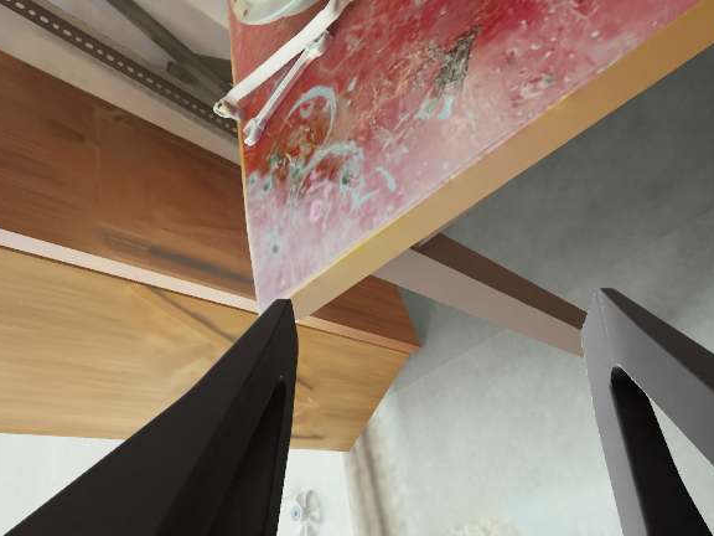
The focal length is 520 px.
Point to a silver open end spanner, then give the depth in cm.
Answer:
(288, 82), 51.5 cm

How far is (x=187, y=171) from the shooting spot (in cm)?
112.6

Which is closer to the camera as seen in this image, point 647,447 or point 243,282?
point 647,447

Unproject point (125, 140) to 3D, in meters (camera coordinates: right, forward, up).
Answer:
(-0.453, 1.051, 0.250)

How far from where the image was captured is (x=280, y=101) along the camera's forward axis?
1.725ft

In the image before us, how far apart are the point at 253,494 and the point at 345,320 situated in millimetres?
1084

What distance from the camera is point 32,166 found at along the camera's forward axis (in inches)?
33.50

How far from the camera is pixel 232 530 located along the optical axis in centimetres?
8.6

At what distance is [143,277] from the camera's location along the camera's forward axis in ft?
2.892

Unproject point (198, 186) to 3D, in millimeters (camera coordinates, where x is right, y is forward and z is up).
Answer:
(-332, 1119, 172)

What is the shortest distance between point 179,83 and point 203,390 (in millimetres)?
1290

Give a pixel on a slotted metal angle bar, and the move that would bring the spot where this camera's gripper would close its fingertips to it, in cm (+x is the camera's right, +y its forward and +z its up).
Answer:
(180, 88), offset (-42.8, 113.6, 42.8)

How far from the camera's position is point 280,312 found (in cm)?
9.5

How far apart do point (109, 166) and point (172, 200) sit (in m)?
0.121

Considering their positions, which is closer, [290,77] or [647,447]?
[647,447]

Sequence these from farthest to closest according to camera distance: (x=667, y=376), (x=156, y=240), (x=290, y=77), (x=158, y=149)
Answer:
1. (x=158, y=149)
2. (x=156, y=240)
3. (x=290, y=77)
4. (x=667, y=376)

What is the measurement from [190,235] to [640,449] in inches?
38.90

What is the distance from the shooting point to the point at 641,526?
0.081m

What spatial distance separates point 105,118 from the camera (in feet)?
3.458
